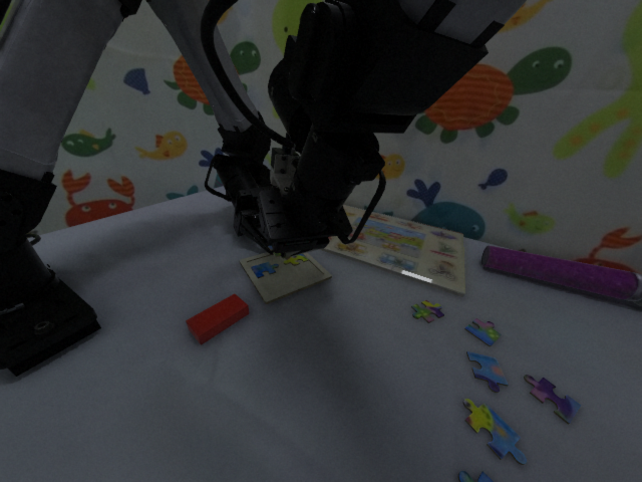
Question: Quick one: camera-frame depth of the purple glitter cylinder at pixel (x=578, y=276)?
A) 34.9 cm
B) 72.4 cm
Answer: A

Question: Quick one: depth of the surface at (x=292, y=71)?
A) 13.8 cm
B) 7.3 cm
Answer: A

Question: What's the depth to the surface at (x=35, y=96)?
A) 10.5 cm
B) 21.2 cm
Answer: B

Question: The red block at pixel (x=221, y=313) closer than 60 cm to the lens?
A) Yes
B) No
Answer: A

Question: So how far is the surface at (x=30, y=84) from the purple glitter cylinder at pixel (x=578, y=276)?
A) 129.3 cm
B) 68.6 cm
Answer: B

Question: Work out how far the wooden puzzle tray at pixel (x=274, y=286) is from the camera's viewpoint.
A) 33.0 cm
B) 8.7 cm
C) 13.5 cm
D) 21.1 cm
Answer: A

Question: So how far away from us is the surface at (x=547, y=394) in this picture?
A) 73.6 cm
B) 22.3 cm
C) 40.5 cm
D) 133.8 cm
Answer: B

